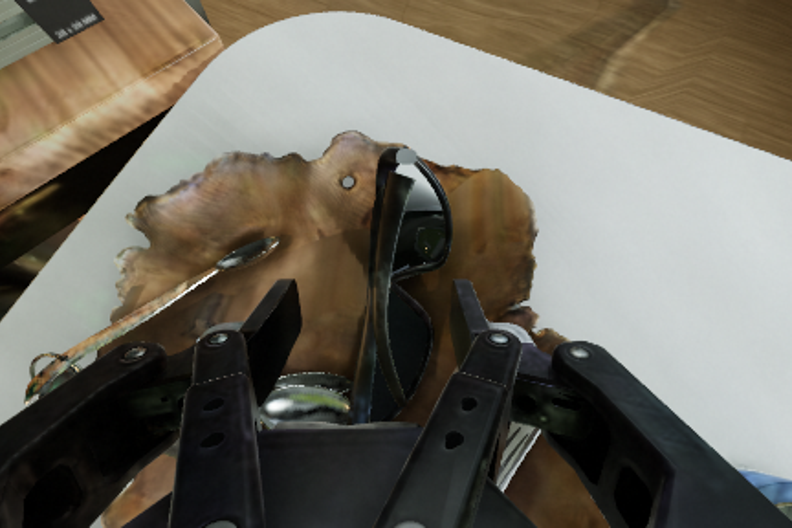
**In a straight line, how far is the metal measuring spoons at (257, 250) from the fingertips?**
9.3 cm.

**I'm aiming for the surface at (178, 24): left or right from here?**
Left.

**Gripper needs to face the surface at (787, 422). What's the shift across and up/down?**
23.0 cm to the right, 9.8 cm down.

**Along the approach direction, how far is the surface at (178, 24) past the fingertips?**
20.6 cm.

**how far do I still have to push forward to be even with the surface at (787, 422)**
3.1 cm.

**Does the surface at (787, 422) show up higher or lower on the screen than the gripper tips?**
Lower.

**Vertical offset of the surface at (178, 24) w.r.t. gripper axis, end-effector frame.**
12.7 cm up.

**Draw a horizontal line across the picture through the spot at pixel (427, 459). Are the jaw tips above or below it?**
Above.

